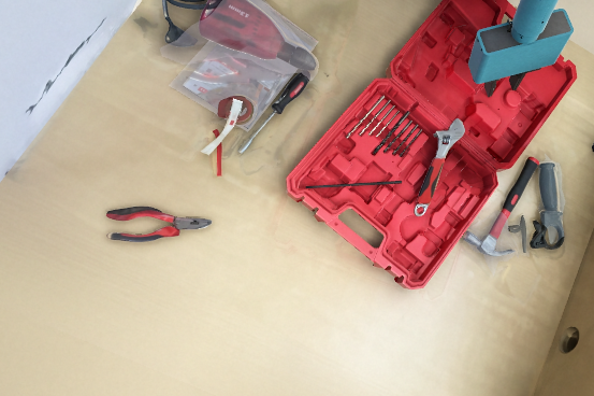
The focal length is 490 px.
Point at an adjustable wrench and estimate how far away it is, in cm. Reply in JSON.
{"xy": [429, 185], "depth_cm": 90.0}
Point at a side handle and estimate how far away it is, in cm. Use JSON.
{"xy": [552, 194], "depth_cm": 96.8}
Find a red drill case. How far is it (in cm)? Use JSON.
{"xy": [496, 140], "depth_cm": 95.0}
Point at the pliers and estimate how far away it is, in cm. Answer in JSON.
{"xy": [129, 212], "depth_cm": 81.3}
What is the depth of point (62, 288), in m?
0.790
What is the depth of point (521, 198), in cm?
98.6
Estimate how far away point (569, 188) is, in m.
1.012
